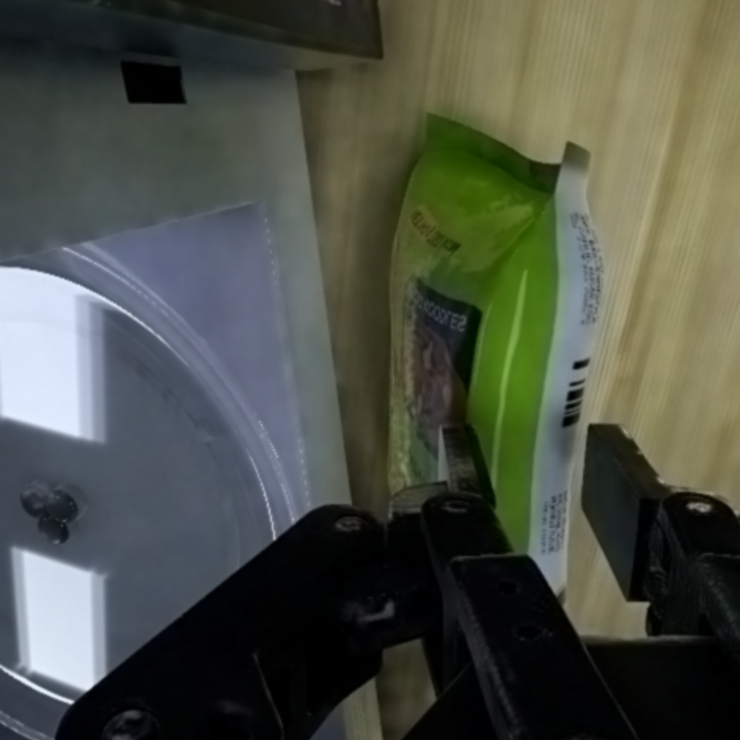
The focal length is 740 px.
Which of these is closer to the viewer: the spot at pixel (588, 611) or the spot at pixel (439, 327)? The spot at pixel (439, 327).
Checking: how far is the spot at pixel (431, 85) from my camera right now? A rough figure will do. 0.25 m.
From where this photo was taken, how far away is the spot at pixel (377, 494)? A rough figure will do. 0.31 m.
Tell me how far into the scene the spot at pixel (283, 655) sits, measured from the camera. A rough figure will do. 0.10 m.
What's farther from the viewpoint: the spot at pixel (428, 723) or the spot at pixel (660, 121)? The spot at pixel (660, 121).
